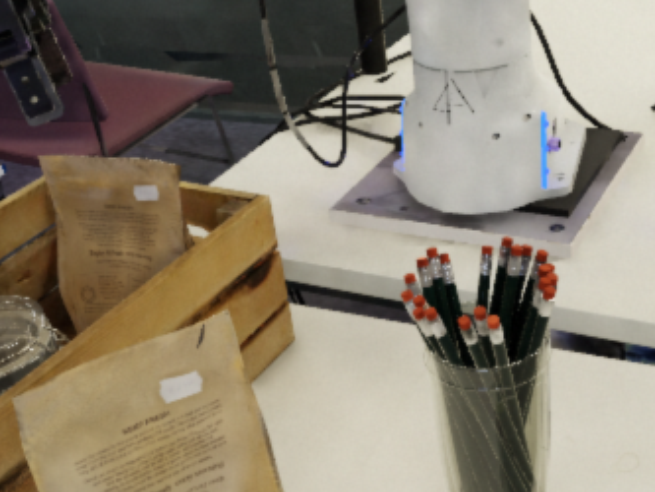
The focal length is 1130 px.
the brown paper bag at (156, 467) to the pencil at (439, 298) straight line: 19.6cm
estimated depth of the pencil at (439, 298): 69.6cm
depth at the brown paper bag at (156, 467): 63.2cm
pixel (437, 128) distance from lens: 103.2cm
